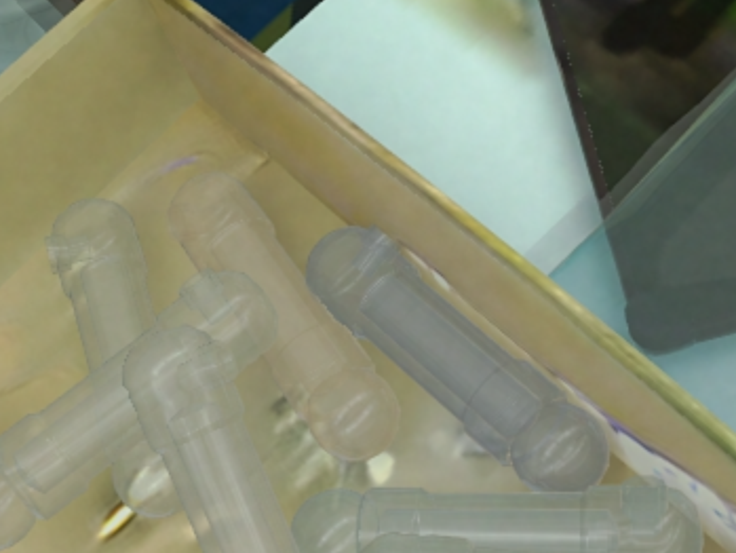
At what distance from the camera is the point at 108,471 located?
366 millimetres

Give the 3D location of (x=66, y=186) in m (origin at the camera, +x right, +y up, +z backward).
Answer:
(-0.087, 0.026, -0.399)

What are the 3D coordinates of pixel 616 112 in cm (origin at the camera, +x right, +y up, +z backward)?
(6.6, 4.3, -37.1)

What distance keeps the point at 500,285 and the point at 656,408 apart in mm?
48

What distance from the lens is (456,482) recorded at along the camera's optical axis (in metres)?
0.341

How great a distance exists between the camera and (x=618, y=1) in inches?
15.26

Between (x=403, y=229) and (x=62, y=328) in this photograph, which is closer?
(x=403, y=229)

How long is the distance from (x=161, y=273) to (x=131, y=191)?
3.1 cm

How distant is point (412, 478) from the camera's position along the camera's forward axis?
1.130 feet

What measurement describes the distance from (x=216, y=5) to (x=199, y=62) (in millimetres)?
1081

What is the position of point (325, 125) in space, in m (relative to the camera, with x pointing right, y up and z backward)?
(-0.010, 0.036, -0.338)

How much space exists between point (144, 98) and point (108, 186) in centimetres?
2.9

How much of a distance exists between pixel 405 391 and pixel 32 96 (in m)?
0.128

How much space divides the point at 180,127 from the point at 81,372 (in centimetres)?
8.1

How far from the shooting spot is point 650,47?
37.8 cm

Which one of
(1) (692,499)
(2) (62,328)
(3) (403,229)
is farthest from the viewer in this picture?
(2) (62,328)

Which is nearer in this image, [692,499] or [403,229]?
[692,499]

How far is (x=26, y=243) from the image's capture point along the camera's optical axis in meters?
0.400

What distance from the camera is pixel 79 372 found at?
0.382m

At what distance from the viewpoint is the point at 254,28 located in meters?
1.413

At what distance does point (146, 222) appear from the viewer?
400 mm

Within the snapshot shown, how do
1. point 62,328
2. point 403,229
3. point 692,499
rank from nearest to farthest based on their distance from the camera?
1. point 692,499
2. point 403,229
3. point 62,328
